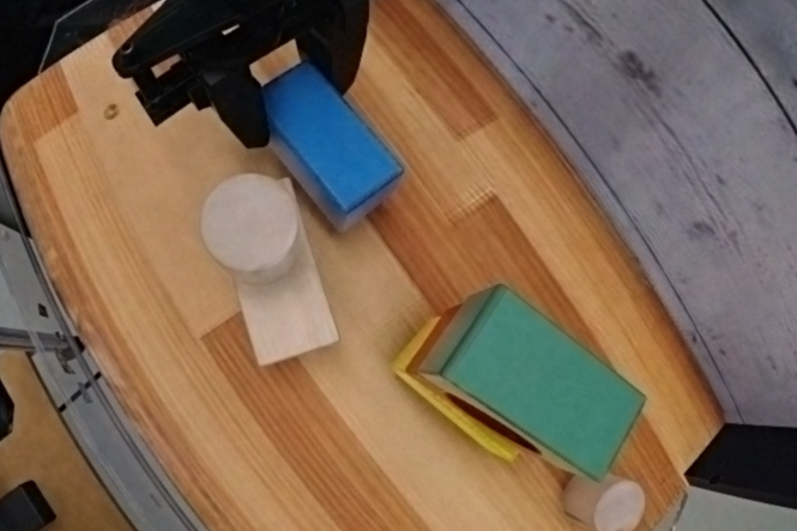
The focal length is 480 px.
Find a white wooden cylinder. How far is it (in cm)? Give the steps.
Location: (257, 225)
Endpoints: (218, 263), (289, 192)
Size in the image = sqrt((289 - 218)**2 + (263 - 192)**2) = 100 px
Actual size ~ 2.8 cm
Distance = focal length * actual size / size in the image = 480 * 2.8 / 100 = 13.4 cm
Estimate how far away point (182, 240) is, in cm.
19.5
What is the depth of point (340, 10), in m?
0.144
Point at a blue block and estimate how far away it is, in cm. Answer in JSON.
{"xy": [314, 138], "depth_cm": 16.7}
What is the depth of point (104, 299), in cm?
18.2
